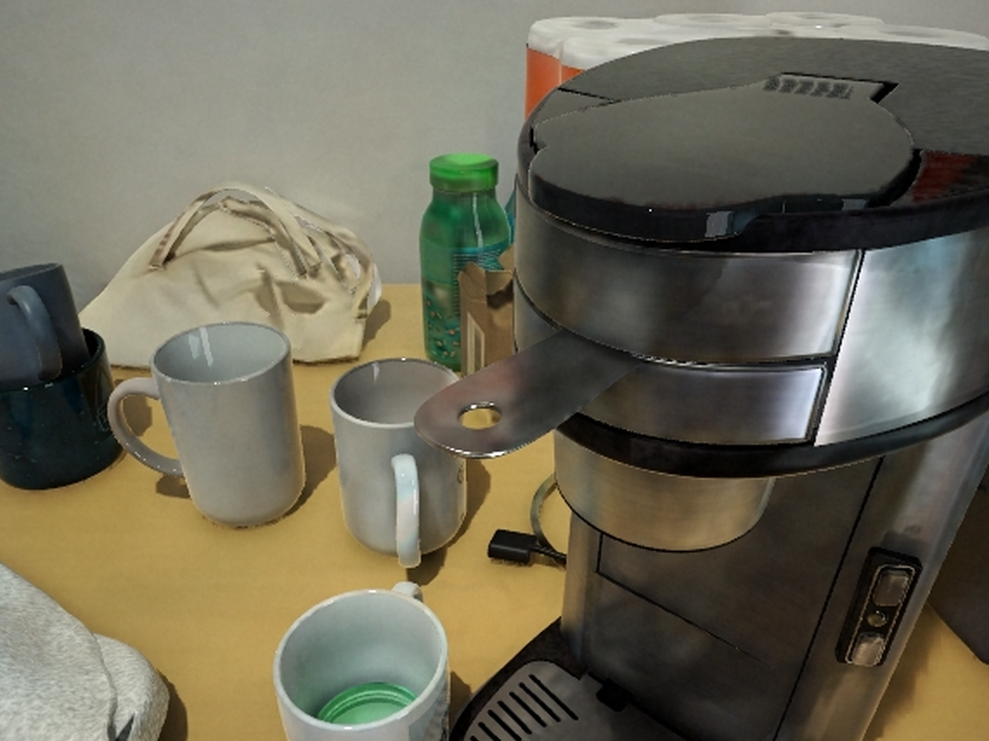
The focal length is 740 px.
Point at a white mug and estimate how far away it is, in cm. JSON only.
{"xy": [323, 651], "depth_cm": 36.9}
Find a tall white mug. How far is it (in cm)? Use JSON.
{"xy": [250, 386], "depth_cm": 46.6}
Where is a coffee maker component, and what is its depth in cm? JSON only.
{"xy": [551, 393], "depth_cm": 15.4}
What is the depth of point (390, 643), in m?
0.381
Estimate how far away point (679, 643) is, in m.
0.344
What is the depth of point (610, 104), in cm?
21.7
